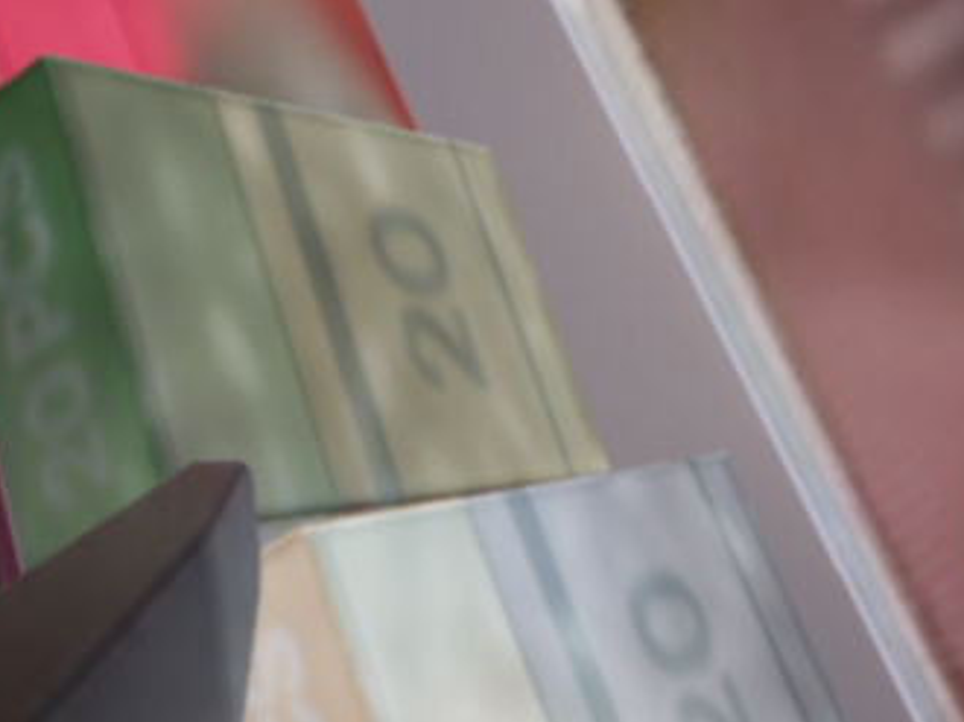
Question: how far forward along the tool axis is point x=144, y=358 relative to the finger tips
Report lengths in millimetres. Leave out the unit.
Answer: 43

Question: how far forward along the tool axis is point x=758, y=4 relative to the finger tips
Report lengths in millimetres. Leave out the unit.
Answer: 127

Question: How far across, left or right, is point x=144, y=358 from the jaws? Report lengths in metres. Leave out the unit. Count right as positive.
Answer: -0.045

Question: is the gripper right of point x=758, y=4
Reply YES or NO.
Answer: NO

